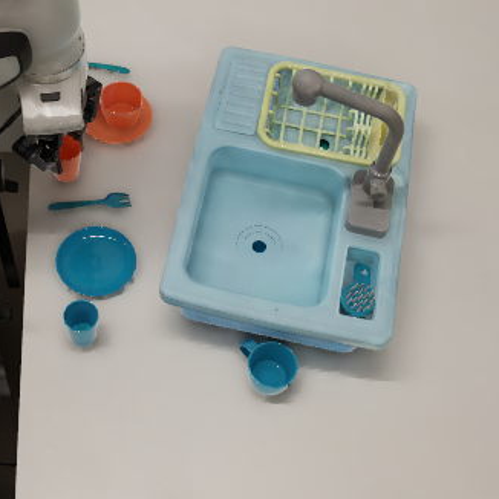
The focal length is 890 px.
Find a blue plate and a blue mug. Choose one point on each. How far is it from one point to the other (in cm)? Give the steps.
Blue plate: at (88, 259), depth ≈ 111.1 cm
Blue mug: at (268, 366), depth ≈ 105.8 cm
Difference in the image plane ≈ 25.5 cm
Depth difference = 111.1 − 105.8 = 5.3 cm
Total distance = √(difference in the image plane² + depth difference²) = √(25.5² + 5.3²) = 26.0 cm
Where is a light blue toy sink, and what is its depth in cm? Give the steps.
Position in the image: (239, 250)
Edge pixels: (186, 172), (405, 219)
Apparent span = √((405 − 186)² + (219 − 172)²) = 224 px
Physical span ≈ 26.8 cm
Distance from the camera = focal length × physical span / apparent span = 890 × 26.8 / 224 = 106.5 cm
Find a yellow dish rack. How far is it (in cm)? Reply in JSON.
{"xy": [375, 132], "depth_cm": 114.2}
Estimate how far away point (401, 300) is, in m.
1.121
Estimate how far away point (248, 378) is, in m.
1.051
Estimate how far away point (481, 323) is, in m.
1.114
